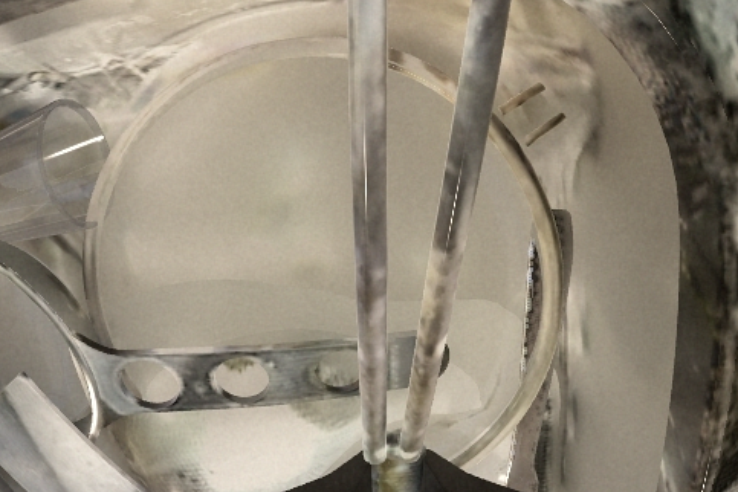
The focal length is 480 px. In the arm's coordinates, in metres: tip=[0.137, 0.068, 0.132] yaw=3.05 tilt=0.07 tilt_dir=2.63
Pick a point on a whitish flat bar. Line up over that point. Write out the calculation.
Whitish flat bar: at (84, 488)
Where the gripper would land: (386, 386)
Error right in the picture: about -0.133 m
Error up in the picture: about -0.053 m
Picture right, in the arm's axes = (cos(yaw), sin(yaw)) = (cos(3.05), sin(3.05)) = (-0.996, 0.091)
Picture up, in the arm's axes = (-sin(yaw), cos(yaw)) = (-0.091, -0.996)
Move = error right * picture right + error up * picture up = -0.133 * (-0.996, 0.091) + (-0.053) * (-0.091, -0.996) = (0.137, 0.041) m
Target = tip + move = (0.137, 0.068) + (0.137, 0.041) = (0.274, 0.109) m
Length of the move = sqrt(0.137^2 + 0.041^2) = 0.143 m
Lined up to begin with (within 0.02 m)? 0.143 >= 0.02, so no
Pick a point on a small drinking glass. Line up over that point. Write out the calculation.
Small drinking glass: at (20, 190)
Where the gripper would land: (386, 386)
Error right in the picture: about -0.131 m
Error up in the picture: about 0.076 m
Picture right, in the arm's axes = (cos(yaw), sin(yaw)) = (cos(3.05), sin(3.05)) = (-0.996, 0.091)
Picture up, in the arm's axes = (-sin(yaw), cos(yaw)) = (-0.091, -0.996)
Move = error right * picture right + error up * picture up = -0.131 * (-0.996, 0.091) + 0.076 * (-0.091, -0.996) = (0.124, -0.088) m
Target = tip + move = (0.137, 0.068) + (0.124, -0.088) = (0.261, -0.020) m
Length of the move = sqrt(0.124^2 + (-0.088)^2) = 0.152 m
Lined up to begin with (within 0.02 m)? 0.152 >= 0.02, so no
